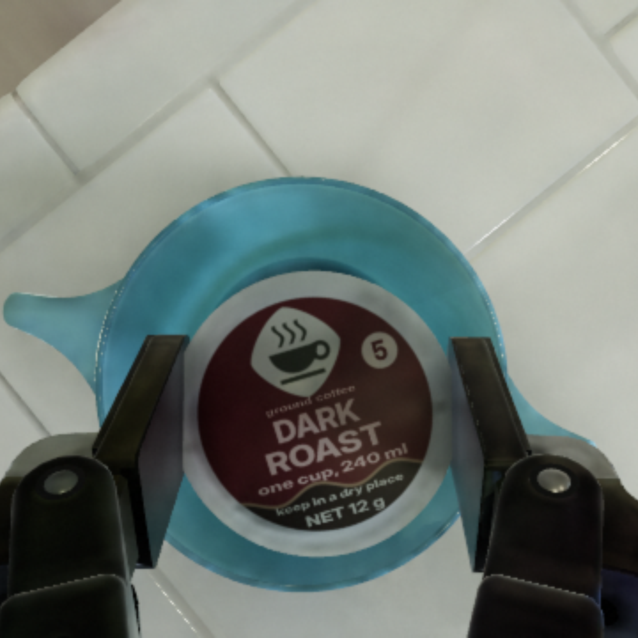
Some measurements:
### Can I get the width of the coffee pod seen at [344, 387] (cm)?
I'd put it at 5 centimetres.

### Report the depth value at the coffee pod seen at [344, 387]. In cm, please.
13 centimetres.

